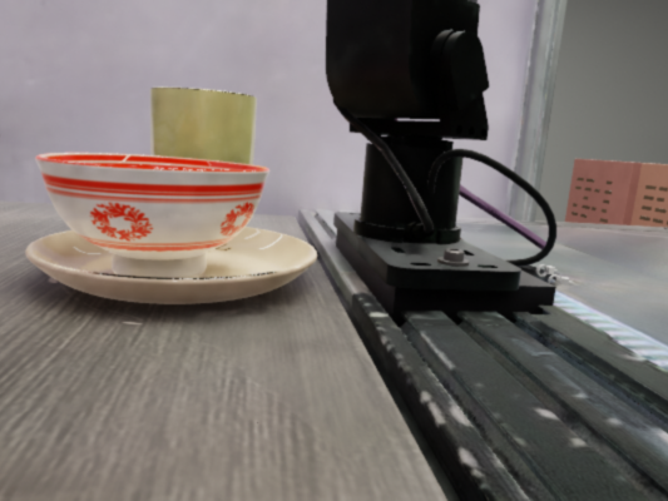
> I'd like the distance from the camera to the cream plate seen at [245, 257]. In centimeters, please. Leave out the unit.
33.7
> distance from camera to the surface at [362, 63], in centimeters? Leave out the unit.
29.7
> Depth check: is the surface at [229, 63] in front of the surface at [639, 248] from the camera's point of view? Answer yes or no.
no
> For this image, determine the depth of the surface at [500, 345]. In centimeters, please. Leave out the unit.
22.5
